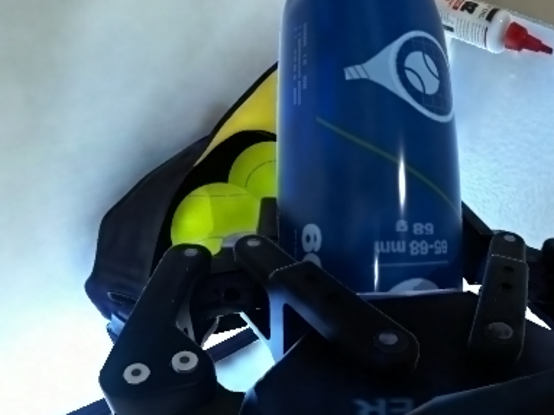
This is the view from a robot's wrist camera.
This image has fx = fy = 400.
1. From the camera's point of view, which is nearer: the white bottle seen at [465, 22] or point [447, 372]?
Point [447, 372].
2. the depth at point [412, 227] (cm)?
11.9cm.
3. I want to know how far point [439, 311] is from the camera. Use cm.
9.0cm.
4. How much distance separates the camera from point [411, 337] (cm)?
7.3cm.
5. How far does point [216, 203] lie from the point of view of this shot (cm)?
23.1cm.
